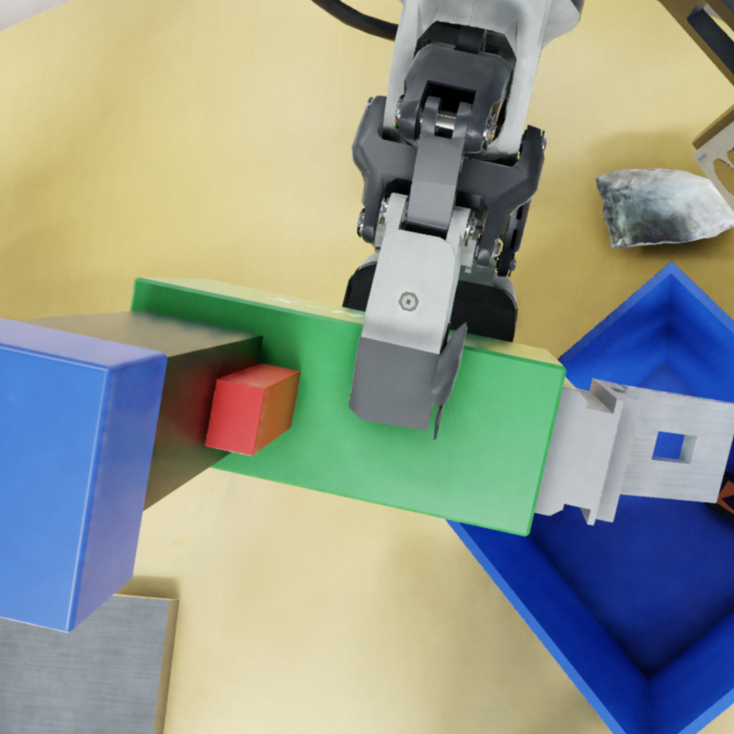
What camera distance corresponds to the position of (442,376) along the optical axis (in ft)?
0.666

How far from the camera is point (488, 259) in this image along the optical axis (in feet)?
0.692

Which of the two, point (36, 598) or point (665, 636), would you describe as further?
point (665, 636)

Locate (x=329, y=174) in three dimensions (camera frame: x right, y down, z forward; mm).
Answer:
(-20, -107, 463)

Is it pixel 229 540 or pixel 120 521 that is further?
pixel 229 540

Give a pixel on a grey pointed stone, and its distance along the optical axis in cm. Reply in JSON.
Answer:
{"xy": [672, 210], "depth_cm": 36.5}

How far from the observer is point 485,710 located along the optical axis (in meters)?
0.371

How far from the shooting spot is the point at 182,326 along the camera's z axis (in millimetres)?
211

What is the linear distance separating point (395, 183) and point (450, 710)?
0.866 feet

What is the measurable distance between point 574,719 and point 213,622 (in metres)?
0.184

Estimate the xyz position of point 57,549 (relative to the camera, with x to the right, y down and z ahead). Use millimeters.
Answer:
(-44, 26, 120)

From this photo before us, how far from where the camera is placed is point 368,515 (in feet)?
1.345

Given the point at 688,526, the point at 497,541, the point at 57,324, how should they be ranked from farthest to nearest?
the point at 688,526 > the point at 497,541 > the point at 57,324

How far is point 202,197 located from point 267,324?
0.928 ft

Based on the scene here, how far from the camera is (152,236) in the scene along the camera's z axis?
49.1 cm

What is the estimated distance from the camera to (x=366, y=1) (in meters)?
0.482

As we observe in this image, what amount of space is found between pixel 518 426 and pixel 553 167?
0.792 ft

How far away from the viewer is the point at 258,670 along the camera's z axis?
0.410 metres
